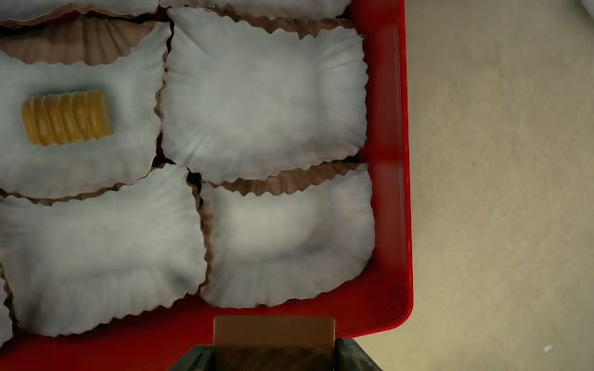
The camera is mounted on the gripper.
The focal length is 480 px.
1. The golden brown ridged chocolate seen at (x=69, y=121), left or right of the fingertips, and how much (cm)? Round it. Answer in JSON. Count right as positive.
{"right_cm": -8}
2. How far apart sideways are the gripper tips and the white paper cup seen at (x=258, y=258), and in what direction (cm)? Round it. Answer in JSON. Positive means right.
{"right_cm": -1}
3. Distance the end effector must still advance to draw level with the golden brown ridged chocolate seen at (x=69, y=121) (cm)? Round it. Answer in JSON.
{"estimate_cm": 9}
